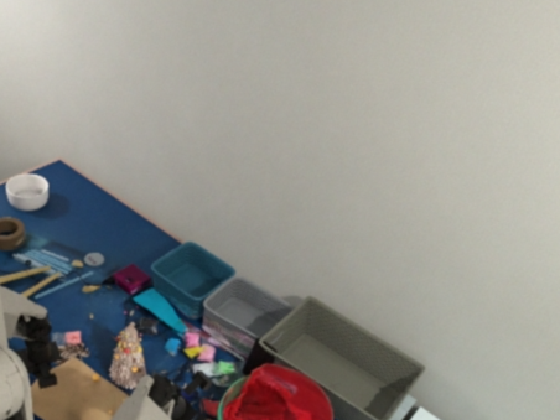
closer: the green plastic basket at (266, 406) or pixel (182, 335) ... The green plastic basket at (266, 406)
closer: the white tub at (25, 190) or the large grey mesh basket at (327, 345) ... The large grey mesh basket
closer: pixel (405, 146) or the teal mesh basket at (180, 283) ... Pixel (405, 146)
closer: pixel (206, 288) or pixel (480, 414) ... Pixel (480, 414)
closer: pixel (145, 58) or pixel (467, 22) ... Pixel (467, 22)
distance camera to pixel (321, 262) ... 6.8 feet
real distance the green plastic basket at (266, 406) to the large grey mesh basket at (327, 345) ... 1.3 feet
